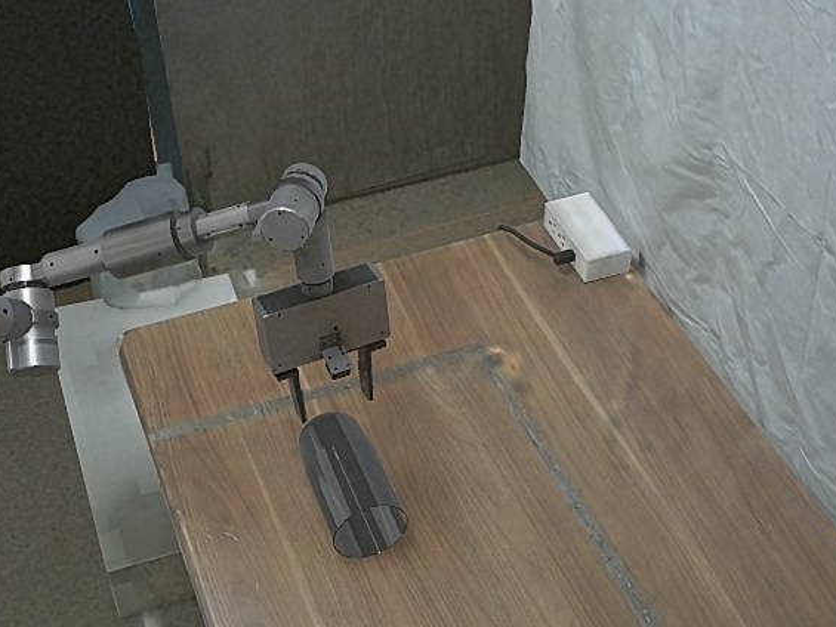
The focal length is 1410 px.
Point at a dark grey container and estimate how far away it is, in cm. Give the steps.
Pixel: (361, 522)
Edges: (321, 413), (379, 552)
Apparent size = √((379 − 321)² + (552 − 413)²) = 151 px
Real size ≈ 18.4 cm
Distance from the camera = focal length × real size ÷ apparent size = 1410 × 18.4 ÷ 151 = 171.8 cm
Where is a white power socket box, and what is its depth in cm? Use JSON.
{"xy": [588, 228], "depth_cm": 202.3}
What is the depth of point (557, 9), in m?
1.980
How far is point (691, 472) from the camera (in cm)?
175.1
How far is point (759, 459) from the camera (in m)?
1.758
